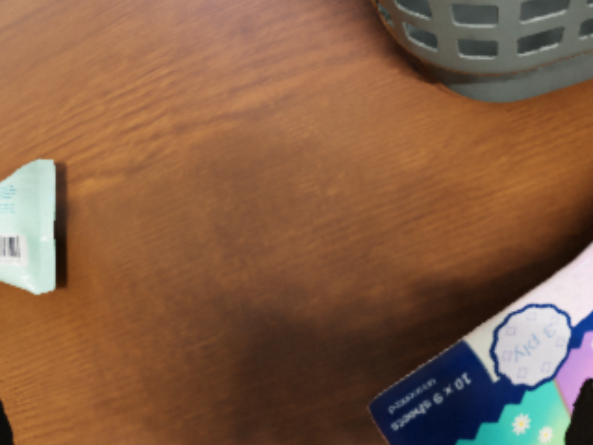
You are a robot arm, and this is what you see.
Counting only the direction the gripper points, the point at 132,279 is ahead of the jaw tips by 19 cm.
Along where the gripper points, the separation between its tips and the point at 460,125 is 21 cm.
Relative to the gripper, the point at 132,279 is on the left.
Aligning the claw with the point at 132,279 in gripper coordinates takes 8 cm to the left and 8 cm down.
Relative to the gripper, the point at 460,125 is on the right.
